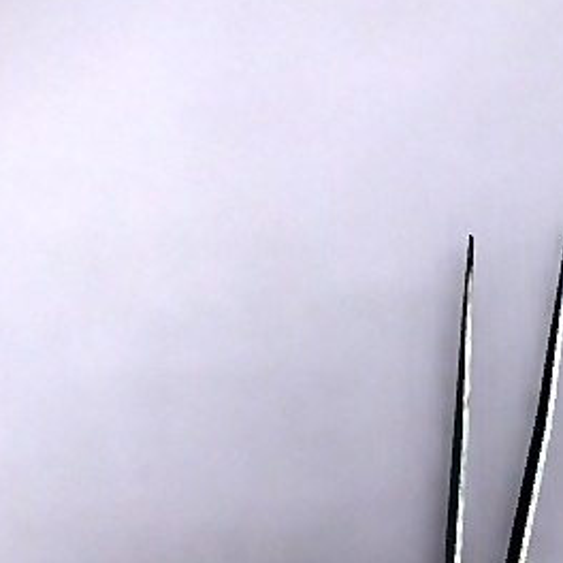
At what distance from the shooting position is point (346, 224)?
179mm

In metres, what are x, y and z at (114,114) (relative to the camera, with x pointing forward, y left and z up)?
(0.170, 0.021, 0.021)

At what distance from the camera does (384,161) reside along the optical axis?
176 mm

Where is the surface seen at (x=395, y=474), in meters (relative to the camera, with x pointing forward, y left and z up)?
(0.198, -0.017, -0.028)

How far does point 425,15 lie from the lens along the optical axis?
16.7 centimetres

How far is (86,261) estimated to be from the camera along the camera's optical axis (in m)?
0.180

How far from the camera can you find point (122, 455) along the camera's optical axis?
0.194m

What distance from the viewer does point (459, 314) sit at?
186mm

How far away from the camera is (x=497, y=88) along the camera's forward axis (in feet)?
0.564

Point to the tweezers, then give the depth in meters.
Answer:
(529, 500), 0.197 meters

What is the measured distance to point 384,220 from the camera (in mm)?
179
